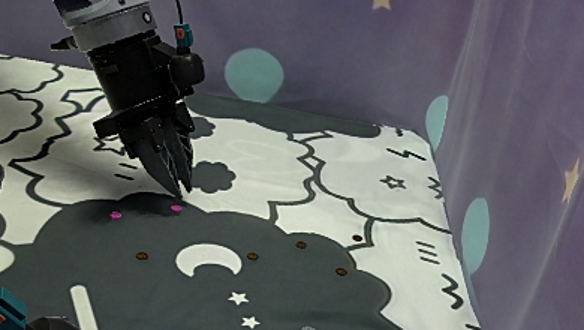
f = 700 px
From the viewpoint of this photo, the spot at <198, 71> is 67.6 cm away.
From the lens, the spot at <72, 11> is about 68.7 cm away.
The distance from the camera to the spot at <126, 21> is 66.9 cm.
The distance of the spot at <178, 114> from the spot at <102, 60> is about 9.2 cm.
